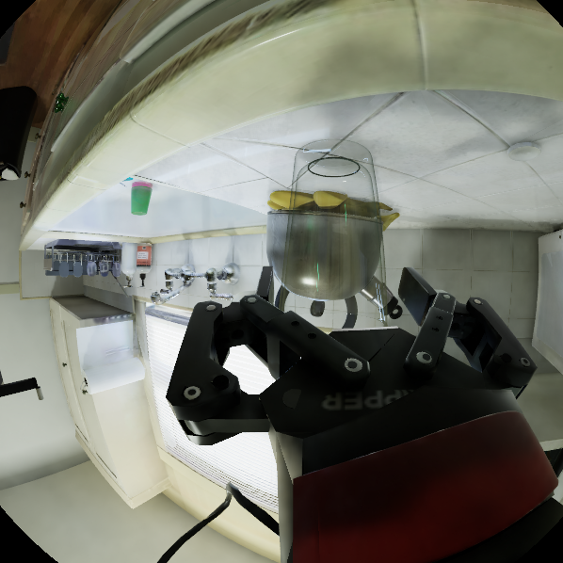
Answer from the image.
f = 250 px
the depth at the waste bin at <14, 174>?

approx. 72.7 cm

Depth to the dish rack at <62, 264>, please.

approx. 69.5 cm

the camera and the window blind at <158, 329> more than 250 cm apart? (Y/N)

N

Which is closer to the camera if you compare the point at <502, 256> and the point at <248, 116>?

the point at <248, 116>

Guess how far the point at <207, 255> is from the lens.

approx. 84.5 cm

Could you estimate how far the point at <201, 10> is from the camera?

approx. 10.4 cm

